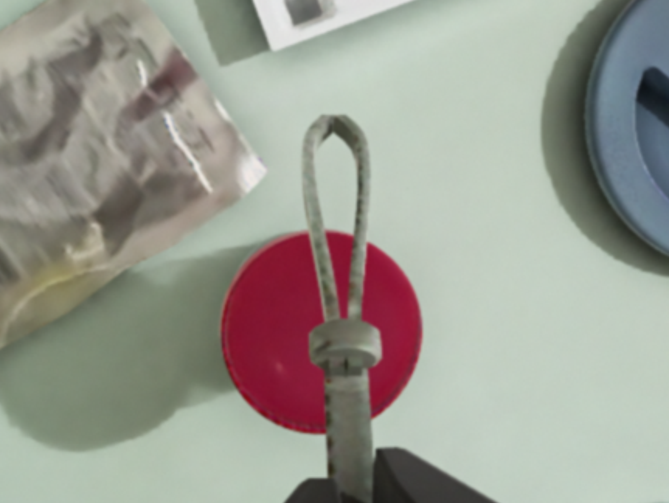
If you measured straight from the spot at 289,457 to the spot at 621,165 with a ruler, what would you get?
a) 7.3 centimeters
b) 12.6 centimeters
b
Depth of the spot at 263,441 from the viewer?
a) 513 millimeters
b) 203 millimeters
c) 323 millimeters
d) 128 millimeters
c
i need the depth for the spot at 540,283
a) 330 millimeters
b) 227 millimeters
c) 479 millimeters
a
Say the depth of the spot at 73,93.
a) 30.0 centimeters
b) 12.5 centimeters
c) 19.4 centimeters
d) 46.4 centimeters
a
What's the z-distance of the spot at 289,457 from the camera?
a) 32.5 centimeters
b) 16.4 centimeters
a
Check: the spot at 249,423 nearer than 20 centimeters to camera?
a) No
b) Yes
a
